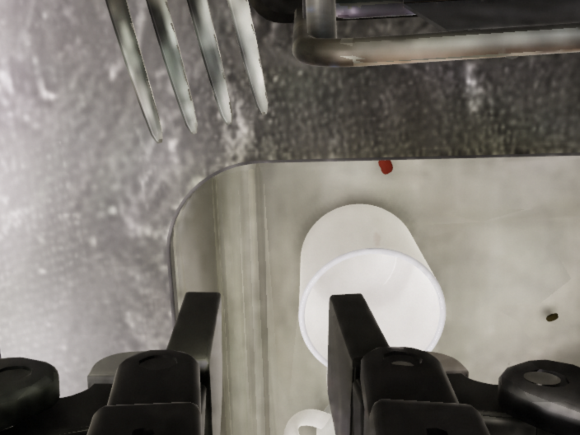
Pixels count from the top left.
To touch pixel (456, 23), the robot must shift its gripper 4.2 centimeters to the right, 6.7 centimeters up and 2.6 centimeters forward.
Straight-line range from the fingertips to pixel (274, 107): 16.3 centimeters.
